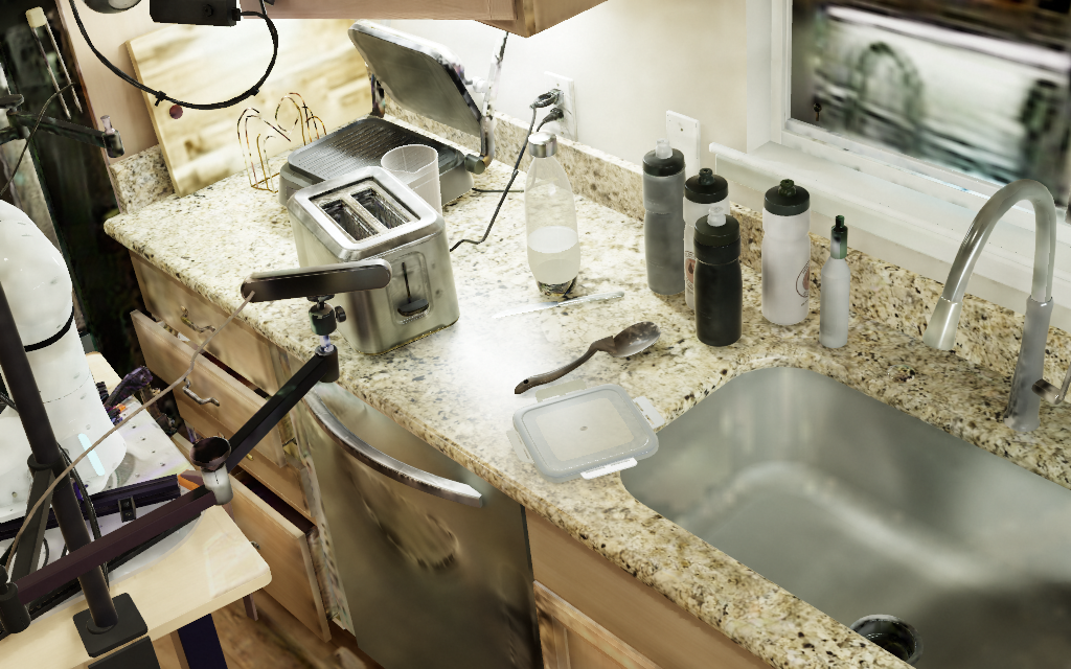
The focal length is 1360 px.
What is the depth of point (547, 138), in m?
2.113
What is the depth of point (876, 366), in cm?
201.6
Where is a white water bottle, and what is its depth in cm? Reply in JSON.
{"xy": [779, 307], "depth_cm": 209.8}
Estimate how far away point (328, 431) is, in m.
2.183
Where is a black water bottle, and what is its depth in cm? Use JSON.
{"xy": [721, 297], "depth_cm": 203.2}
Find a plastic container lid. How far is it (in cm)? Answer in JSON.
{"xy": [604, 409], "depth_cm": 197.6}
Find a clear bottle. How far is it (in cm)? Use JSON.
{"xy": [553, 203], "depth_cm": 214.7}
